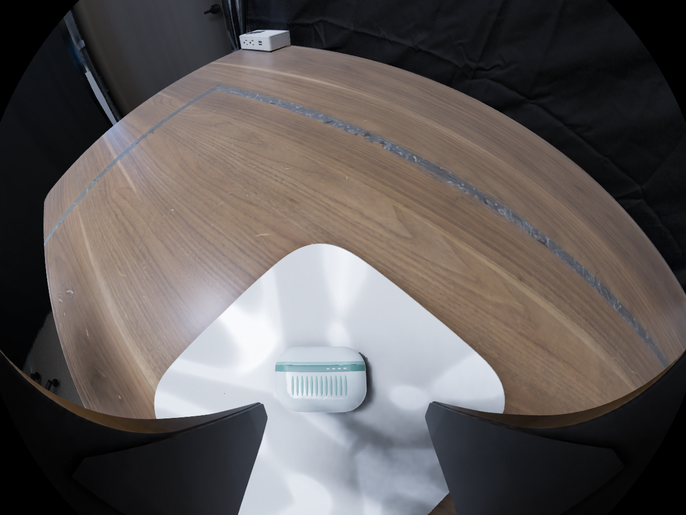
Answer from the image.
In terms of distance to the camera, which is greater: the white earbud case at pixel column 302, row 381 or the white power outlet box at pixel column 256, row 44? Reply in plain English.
It would be the white power outlet box.
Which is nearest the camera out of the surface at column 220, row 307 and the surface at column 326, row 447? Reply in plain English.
The surface at column 326, row 447, I think.
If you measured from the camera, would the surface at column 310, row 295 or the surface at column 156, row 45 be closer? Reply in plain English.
The surface at column 310, row 295 is in front.
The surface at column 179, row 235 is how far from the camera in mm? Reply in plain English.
227 mm from the camera.
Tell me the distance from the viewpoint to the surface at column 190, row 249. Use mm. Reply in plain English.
About 219 mm.
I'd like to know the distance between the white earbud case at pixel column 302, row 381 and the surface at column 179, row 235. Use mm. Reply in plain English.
Somewhere around 196 mm.
